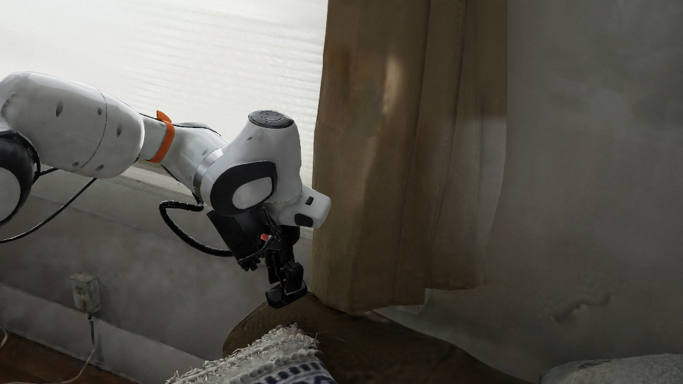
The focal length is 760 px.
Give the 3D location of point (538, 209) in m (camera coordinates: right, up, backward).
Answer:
(0.386, -0.033, -1.494)

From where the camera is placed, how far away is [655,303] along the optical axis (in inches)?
57.77

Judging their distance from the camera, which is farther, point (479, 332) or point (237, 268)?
point (237, 268)

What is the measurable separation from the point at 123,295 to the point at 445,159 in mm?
1201

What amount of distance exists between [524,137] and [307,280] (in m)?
0.58

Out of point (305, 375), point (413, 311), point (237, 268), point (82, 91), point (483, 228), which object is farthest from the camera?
point (237, 268)

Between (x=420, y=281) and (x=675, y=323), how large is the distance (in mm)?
507

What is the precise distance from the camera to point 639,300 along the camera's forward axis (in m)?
1.48

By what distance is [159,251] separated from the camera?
201.3cm

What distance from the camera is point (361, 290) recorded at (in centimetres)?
138.4

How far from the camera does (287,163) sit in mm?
1158

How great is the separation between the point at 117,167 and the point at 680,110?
3.076ft

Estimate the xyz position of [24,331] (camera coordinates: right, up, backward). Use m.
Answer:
(-1.006, -0.443, -2.419)

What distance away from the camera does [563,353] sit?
5.252 ft

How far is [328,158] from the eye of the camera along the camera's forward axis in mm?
1316

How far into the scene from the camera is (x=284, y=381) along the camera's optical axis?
1.19m

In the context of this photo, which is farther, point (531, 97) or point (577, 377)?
point (531, 97)

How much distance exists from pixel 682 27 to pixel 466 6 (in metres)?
0.36

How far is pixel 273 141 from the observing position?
1128mm

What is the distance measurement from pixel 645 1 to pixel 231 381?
0.91 metres

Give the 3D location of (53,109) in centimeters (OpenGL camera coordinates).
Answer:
(-32.8, 9.5, -86.9)

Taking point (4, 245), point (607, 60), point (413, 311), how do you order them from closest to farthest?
point (607, 60)
point (413, 311)
point (4, 245)

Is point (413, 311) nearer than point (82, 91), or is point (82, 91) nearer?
point (82, 91)
